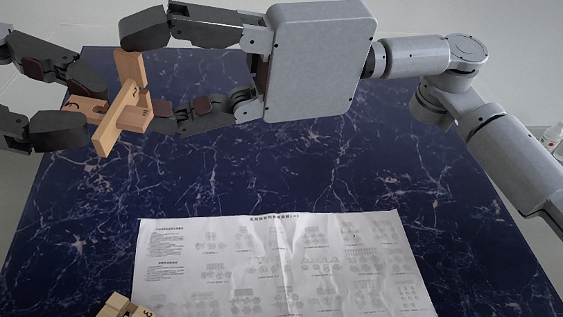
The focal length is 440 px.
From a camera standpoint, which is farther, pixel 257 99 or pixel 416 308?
pixel 416 308

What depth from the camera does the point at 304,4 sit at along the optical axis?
505mm

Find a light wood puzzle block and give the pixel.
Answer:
(142, 311)

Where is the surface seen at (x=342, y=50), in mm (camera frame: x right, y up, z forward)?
(73, 129, 530)

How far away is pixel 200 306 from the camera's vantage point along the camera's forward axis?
592 millimetres

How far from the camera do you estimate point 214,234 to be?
2.221 ft

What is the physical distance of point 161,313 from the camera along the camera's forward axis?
57.9cm

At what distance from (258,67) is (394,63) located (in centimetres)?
17.3

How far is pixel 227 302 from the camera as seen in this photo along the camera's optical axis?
0.60 m

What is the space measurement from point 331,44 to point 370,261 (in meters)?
0.34

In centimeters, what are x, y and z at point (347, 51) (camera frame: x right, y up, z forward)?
(7.9, 12.9, 53.4)

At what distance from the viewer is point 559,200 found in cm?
52.1

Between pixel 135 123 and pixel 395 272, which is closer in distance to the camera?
pixel 135 123

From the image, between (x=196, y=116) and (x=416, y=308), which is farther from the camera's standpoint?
(x=416, y=308)

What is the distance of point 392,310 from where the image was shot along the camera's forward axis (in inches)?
24.31

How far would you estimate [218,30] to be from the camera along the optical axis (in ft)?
1.51

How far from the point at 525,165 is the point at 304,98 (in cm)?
28.3

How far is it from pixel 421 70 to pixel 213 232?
0.38 metres
